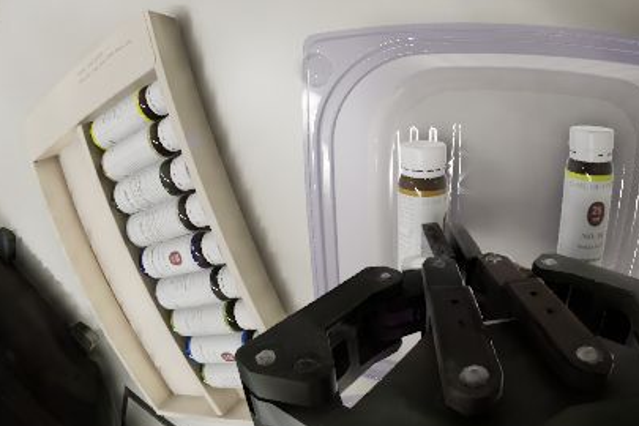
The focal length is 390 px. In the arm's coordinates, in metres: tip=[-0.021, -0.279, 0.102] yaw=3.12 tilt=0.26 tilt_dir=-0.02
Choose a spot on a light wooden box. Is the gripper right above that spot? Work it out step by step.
Light wooden box: pixel (71, 199)
Spot straight below the gripper: (441, 233)
Gap right in the image: about -0.300 m
Gap up in the image: about -0.006 m (measured parallel to the ground, though from here the point appears above the landing spot)
Image right, in the arm's axes = (cos(yaw), sin(yaw)) = (cos(3.12), sin(3.12)) = (-1.000, 0.022)
Image up, in the arm's axes = (-sin(yaw), cos(yaw)) = (-0.022, -1.000)
Move = gap right * image right + gap up * image up = -0.300 * (-1.000, 0.022) + (-0.006) * (-0.022, -1.000) = (0.300, -0.001) m
Target = tip + move = (-0.021, -0.279) + (0.300, -0.001) = (0.279, -0.280) m
Length of the move = sqrt(0.300^2 + (-0.001)^2) = 0.300 m
Lined up (within 0.02 m)? 0.300 >= 0.02, so no
